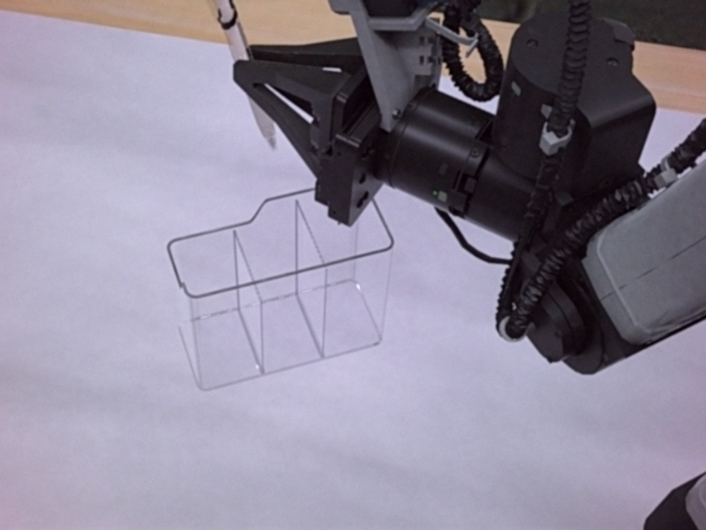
please estimate depth for the clear plastic pen holder at <264, 280>
I need it in centimeters. Digits only. 72.1
Of pixel <498, 313> and pixel <667, 212>, which is a longer way from the camera? pixel <498, 313>
What's the depth to pixel <668, 86>? I need it in centimeters. Digits only. 101.6
